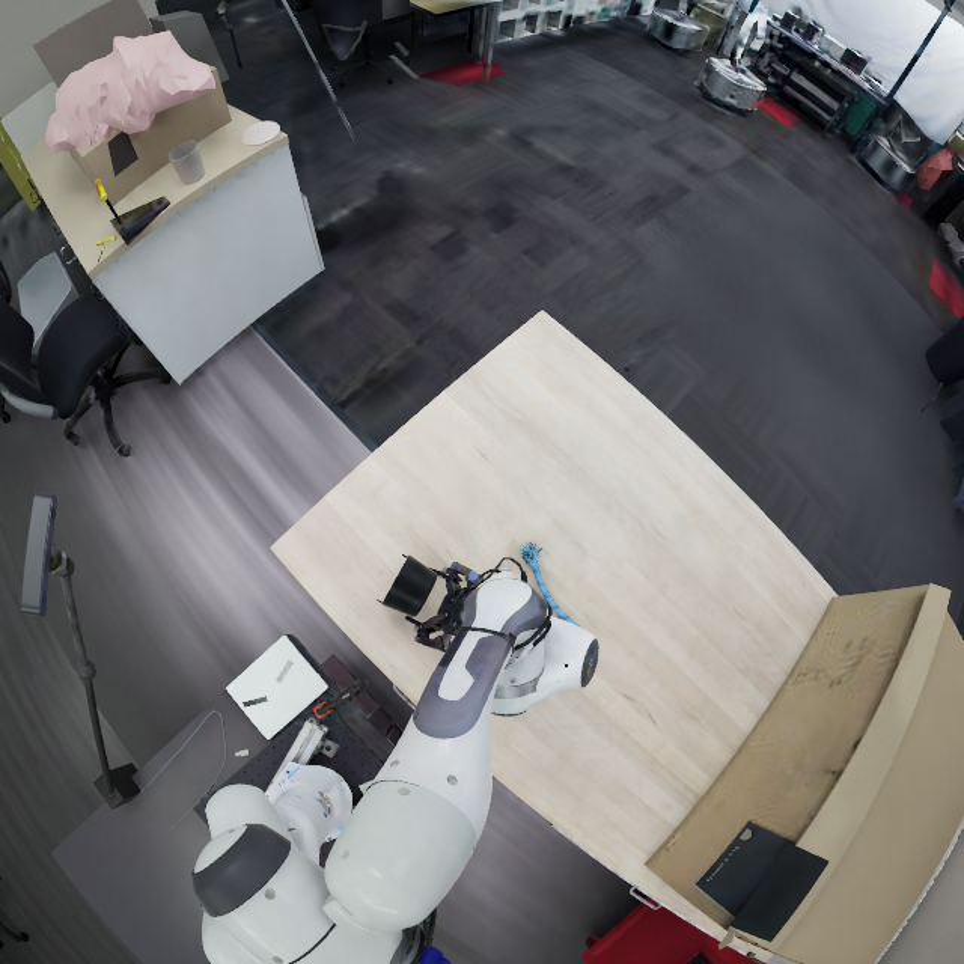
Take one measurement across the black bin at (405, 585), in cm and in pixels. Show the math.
Actual span ≈ 8.7 cm
Opposite edges: (396, 610), (422, 563)
Apparent span = √((422 - 396)² + (610 - 563)²) = 54 px
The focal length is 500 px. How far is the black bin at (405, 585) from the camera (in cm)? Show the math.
Depth = focal length · actual span / apparent span = 500 · 8.7 / 54 = 80.6 cm
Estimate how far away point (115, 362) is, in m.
1.78
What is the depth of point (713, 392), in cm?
211.6
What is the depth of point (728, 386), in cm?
213.5
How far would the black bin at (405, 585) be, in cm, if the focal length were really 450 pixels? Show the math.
Depth = focal length · actual span / apparent span = 450 · 8.7 / 54 = 72.5 cm
